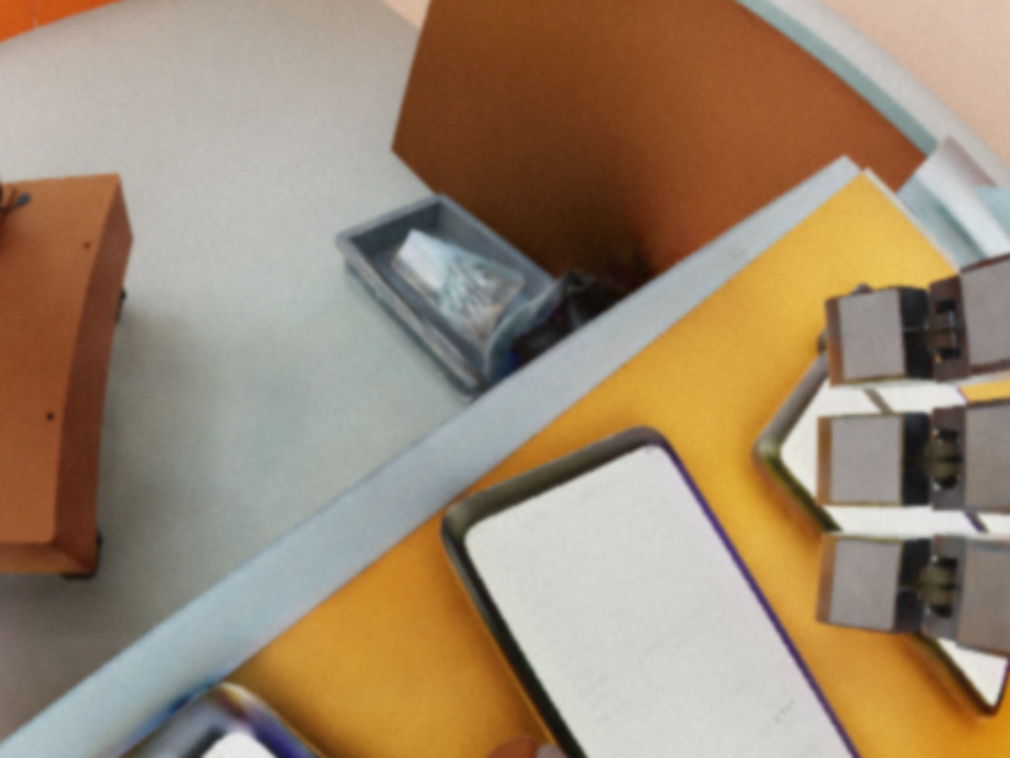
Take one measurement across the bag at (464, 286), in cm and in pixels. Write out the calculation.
Physical size: about 23.3 cm
Edges: (402, 247), (502, 311)
Size in pixels = sqrt((502 - 402)^2 + (311 - 247)^2) = 119 px
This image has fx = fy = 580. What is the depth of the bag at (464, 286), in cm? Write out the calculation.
Depth = focal length * physical size / size in pixels = 580 * 23.3 / 119 = 113.6 cm
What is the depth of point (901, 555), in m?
0.15
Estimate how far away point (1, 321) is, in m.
0.53
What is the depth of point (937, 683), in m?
0.19
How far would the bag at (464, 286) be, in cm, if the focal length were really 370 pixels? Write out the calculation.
Depth = focal length * physical size / size in pixels = 370 * 23.3 / 119 = 72.4 cm
